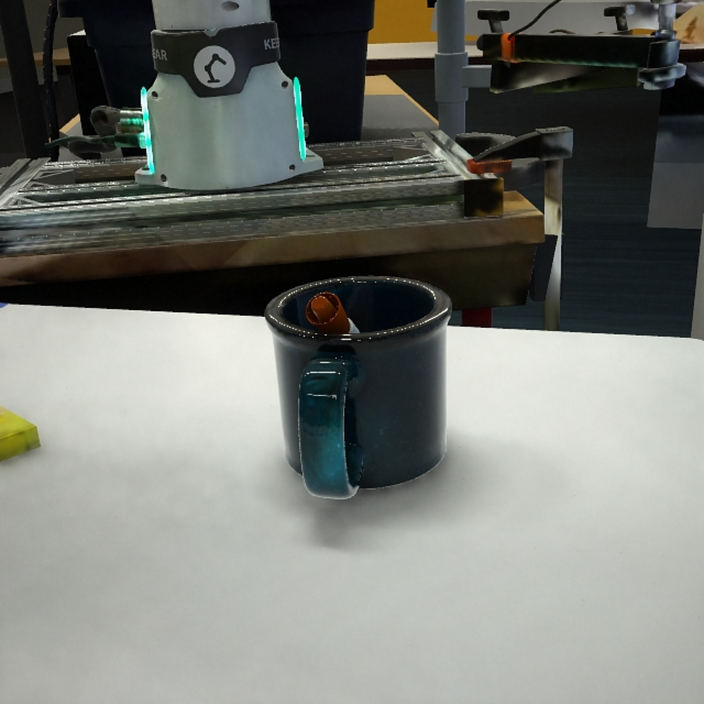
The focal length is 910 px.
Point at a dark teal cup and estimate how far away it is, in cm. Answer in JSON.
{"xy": [329, 388], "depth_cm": 44.5}
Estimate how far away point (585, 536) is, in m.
0.449
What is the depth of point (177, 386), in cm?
64.0
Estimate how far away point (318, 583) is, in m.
0.425
